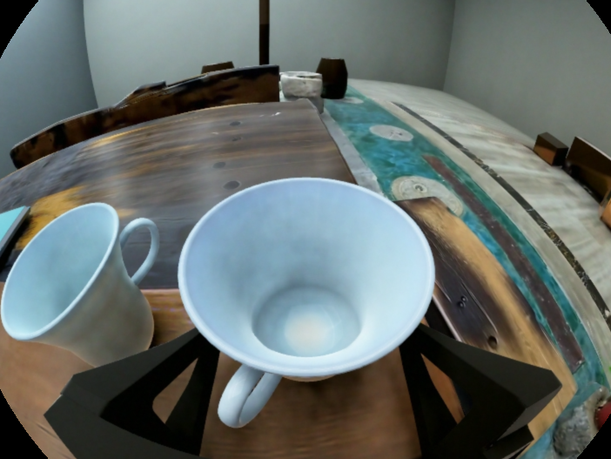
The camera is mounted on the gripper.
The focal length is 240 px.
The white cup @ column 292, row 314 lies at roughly 136 mm from the camera.
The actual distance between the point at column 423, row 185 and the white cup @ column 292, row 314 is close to 1675 mm.
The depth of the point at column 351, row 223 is 112 mm.
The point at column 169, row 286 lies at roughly 157 mm from the camera.
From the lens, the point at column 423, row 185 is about 1546 mm away.
